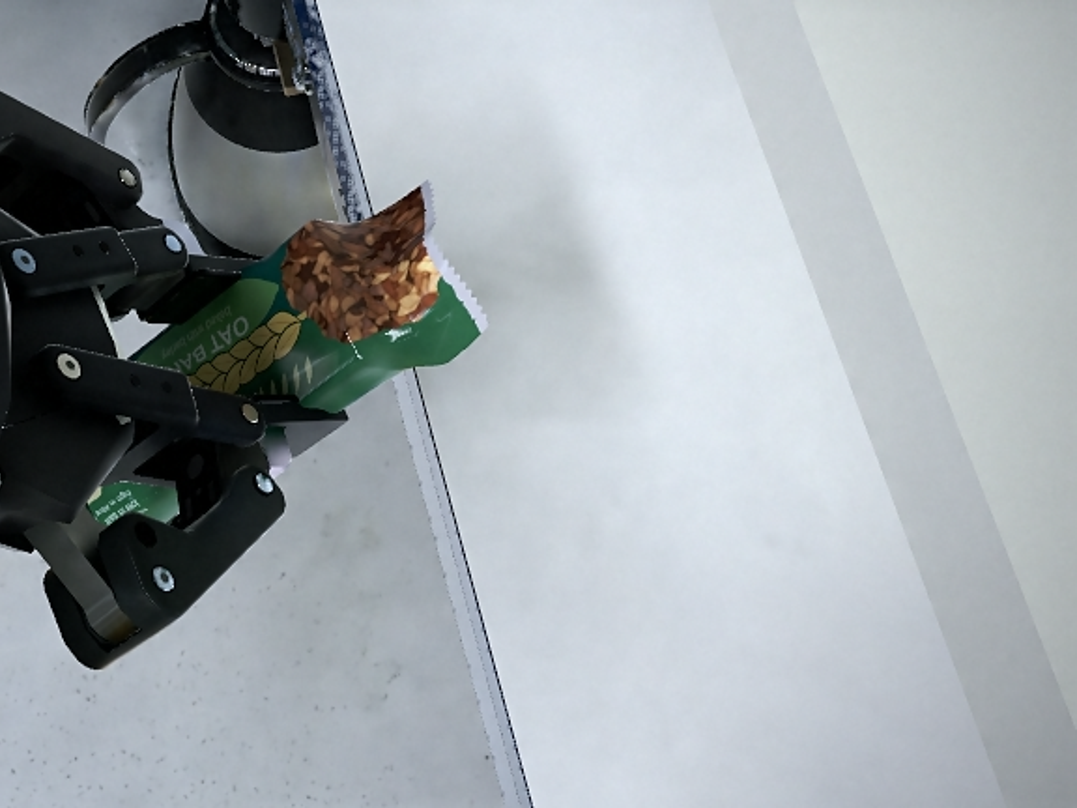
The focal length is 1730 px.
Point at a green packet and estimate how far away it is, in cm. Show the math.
Location: (320, 292)
Edge pixels: (270, 252), (342, 409)
Span in pixels = sqrt((342 - 270)^2 + (409 - 252)^2) = 173 px
Real span ≈ 4.2 cm
Depth = focal length * real span / span in pixels = 1730 * 4.2 / 173 = 42.0 cm
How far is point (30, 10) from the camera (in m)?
1.26
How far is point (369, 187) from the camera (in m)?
0.51
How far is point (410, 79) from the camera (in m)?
0.52
